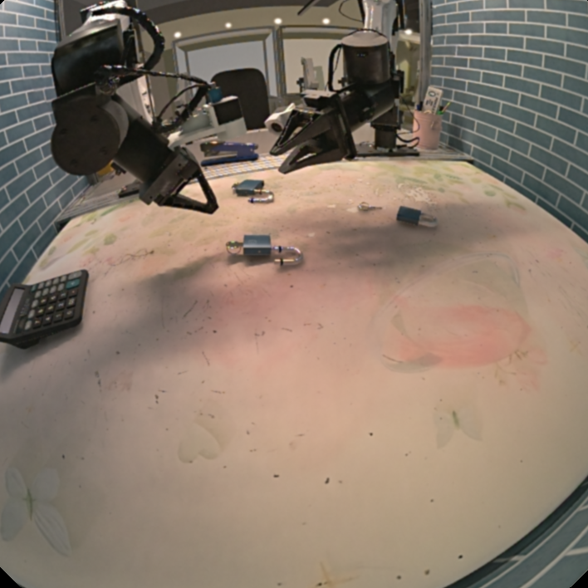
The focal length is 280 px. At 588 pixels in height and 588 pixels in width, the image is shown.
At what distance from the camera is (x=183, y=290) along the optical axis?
0.308 metres

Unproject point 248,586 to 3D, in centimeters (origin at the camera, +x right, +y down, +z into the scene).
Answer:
(-2.8, 18.0, 10.4)

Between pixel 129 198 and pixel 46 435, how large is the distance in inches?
22.65

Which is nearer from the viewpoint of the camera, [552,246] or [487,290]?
[487,290]

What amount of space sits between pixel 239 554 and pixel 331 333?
196mm

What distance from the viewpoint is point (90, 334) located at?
263mm

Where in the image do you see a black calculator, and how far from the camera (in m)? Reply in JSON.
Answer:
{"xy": [41, 301], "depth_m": 0.271}

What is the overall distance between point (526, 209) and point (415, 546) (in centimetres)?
62.7

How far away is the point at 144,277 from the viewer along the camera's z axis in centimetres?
33.1

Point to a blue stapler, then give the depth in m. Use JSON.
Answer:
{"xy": [213, 150], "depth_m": 0.639}

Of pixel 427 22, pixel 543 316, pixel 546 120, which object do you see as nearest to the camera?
pixel 543 316

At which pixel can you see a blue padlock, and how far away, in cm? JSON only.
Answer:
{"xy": [259, 246], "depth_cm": 33.3}

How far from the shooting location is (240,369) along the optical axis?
0.229 meters

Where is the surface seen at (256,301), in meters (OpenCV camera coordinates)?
(-0.039, 0.007, 0.289)

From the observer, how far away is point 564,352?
0.198 meters

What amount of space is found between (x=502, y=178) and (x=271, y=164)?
2.132ft

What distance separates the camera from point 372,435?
18.0 cm

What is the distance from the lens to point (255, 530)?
0.441 ft

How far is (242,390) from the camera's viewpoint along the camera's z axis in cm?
21.4

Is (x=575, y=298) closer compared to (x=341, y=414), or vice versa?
(x=341, y=414)
